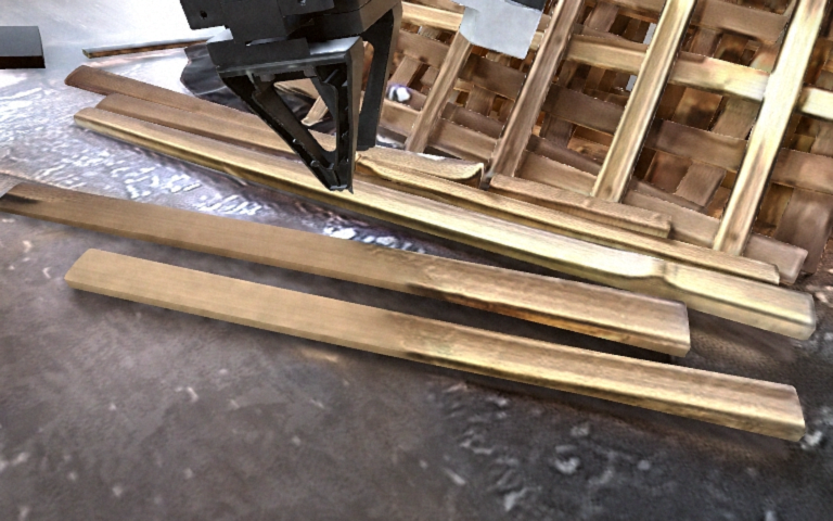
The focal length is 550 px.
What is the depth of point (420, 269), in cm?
31.0
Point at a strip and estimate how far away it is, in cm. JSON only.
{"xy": [577, 300], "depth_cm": 29.7}
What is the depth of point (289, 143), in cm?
26.6
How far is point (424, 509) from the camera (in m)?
0.21
